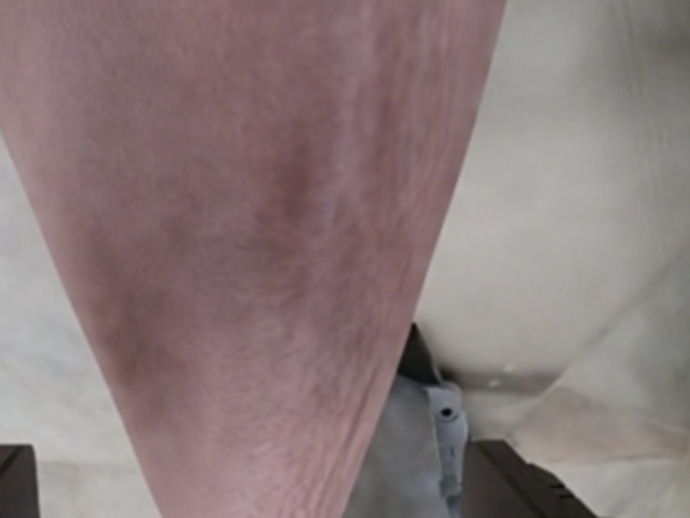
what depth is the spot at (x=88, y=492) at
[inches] 24.0 inches
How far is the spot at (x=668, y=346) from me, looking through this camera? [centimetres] 53.1 centimetres
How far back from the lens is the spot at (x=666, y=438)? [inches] 22.7 inches
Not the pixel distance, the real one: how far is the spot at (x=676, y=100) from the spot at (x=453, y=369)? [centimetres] 22.2 centimetres
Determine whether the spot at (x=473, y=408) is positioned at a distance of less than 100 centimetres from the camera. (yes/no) yes
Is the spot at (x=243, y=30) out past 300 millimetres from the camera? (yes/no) no
